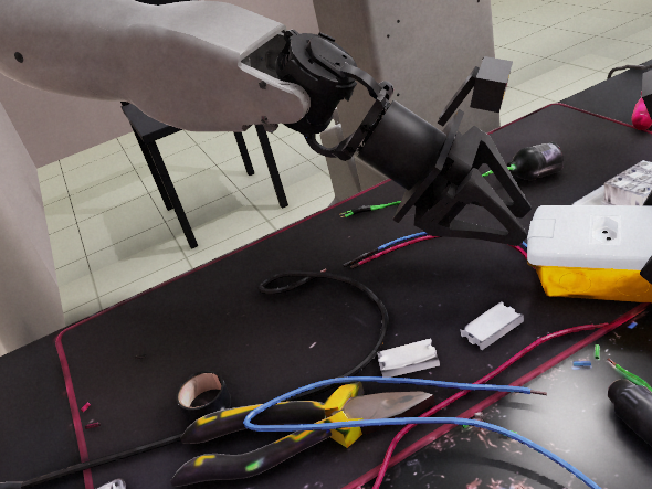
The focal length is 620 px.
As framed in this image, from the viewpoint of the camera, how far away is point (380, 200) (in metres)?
0.729

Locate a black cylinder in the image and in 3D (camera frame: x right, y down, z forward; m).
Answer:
(649,407), at (0.208, 0.105, 0.400)

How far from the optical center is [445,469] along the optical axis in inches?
16.72

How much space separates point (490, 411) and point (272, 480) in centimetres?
16.6

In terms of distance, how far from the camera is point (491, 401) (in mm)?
459

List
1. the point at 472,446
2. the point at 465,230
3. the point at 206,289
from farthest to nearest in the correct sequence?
the point at 206,289, the point at 465,230, the point at 472,446

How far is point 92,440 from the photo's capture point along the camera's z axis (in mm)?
517

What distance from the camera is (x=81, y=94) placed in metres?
0.578

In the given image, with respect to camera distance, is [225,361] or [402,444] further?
[225,361]

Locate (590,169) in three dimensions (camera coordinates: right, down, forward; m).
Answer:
(0.293, -0.083, 0.682)

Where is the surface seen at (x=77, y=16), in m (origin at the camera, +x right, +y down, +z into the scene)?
(-0.217, -0.200, 0.535)

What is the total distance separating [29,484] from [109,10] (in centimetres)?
39.9

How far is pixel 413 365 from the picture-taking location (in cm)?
49.5

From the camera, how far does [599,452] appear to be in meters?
0.410

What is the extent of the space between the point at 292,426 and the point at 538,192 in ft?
1.273

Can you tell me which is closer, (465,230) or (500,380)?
(500,380)

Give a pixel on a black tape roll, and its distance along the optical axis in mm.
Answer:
[186, 389], 520 mm

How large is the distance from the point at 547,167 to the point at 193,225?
1806 mm

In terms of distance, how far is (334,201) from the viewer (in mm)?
1270
